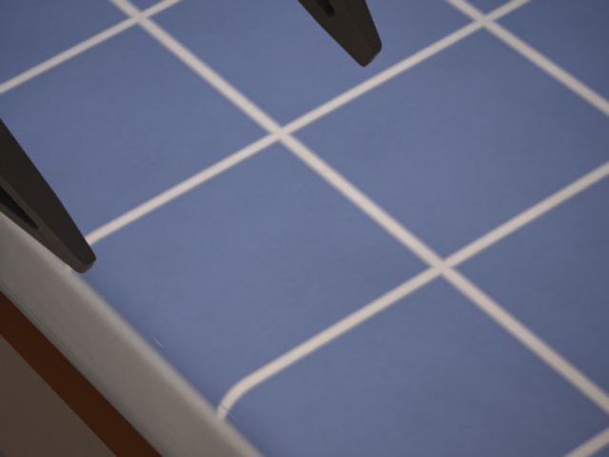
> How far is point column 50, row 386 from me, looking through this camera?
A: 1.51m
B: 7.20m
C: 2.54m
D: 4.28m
A: 1.51m
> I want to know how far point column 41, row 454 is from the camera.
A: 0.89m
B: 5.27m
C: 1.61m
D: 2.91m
C: 1.61m
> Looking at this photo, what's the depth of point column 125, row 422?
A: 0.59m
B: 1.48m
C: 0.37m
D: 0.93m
B: 1.48m
